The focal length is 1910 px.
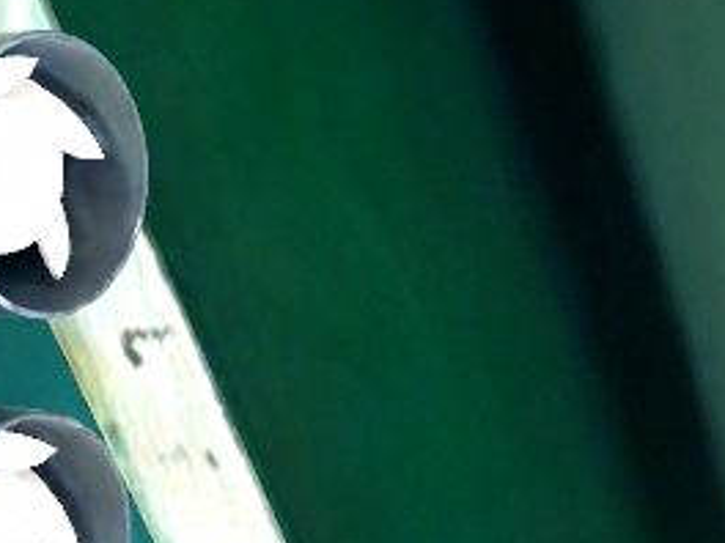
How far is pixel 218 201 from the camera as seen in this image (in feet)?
1.609

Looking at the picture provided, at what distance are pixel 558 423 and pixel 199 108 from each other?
212mm

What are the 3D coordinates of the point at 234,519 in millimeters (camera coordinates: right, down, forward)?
(-32, 63, 486)

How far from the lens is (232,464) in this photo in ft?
1.589

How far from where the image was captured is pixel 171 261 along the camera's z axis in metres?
0.476

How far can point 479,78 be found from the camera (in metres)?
0.593

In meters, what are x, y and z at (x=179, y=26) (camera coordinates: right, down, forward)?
(-0.046, -0.062, 0.476)

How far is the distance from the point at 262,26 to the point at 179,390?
0.103 meters

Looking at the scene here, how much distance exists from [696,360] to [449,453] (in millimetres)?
176

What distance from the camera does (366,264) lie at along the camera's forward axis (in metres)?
0.546

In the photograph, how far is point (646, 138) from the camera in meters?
0.689

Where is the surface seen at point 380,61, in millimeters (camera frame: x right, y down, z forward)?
(5, -61, 549)

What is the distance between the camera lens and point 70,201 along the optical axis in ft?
1.255

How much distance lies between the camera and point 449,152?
0.580 metres

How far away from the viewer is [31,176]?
0.360m
